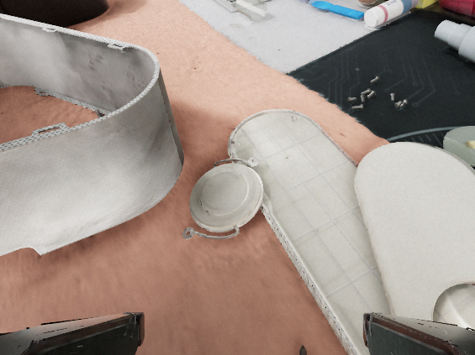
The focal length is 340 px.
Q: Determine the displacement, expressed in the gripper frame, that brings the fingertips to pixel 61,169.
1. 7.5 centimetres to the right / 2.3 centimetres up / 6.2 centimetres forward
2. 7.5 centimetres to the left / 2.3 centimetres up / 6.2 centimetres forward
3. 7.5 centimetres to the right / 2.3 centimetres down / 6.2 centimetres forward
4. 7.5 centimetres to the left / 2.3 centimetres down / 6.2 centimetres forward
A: 2. 7.5 centimetres to the left / 2.3 centimetres up / 6.2 centimetres forward
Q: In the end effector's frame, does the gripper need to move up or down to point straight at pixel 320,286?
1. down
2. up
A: 1. down
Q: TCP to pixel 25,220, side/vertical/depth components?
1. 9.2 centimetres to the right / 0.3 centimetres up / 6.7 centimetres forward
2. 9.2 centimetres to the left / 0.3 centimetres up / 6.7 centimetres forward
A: 2. 9.2 centimetres to the left / 0.3 centimetres up / 6.7 centimetres forward
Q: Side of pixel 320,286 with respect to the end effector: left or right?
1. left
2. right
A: 2. right
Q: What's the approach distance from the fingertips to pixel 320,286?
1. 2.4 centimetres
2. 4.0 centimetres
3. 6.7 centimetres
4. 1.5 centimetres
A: 3. 6.7 centimetres
